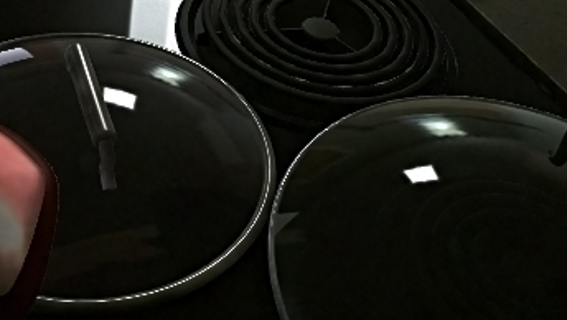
What's the z-distance of point 93,126 from the camera? 44.4 centimeters
From where the camera is, is the glass lid near 500,305 the more distant one compared to point 246,268? Yes or no? no
Compare the depth of point 454,63 and point 167,286. Which is farther? point 454,63
hey which is further back, point 89,111 or point 70,10 point 70,10
please estimate depth for point 70,312 41.8 centimeters
